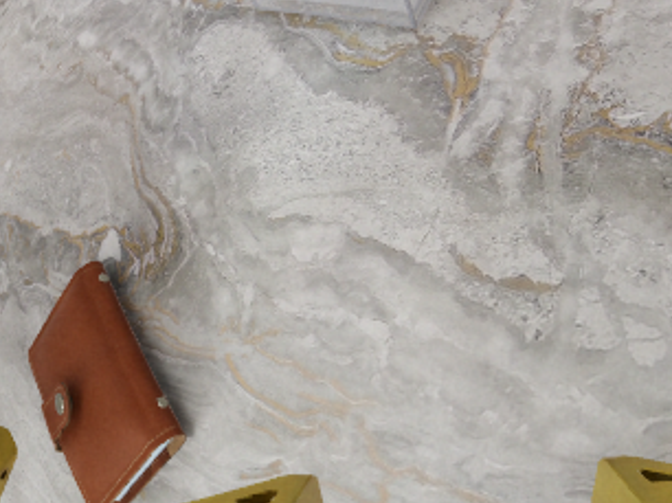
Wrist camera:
**Question:** i need the depth for the brown card holder at x=80, y=350
Answer in cm. Roughly is fine.
**Answer:** Somewhere near 25 cm.

**Question:** What's the range from the camera to the surface at x=214, y=490? Answer in cm. Roughly is fine.
**Answer:** I'd estimate 22 cm.

**Question:** Which is at less depth: the surface at x=528, y=376 or the surface at x=66, y=436?
**Answer:** It's the surface at x=528, y=376.

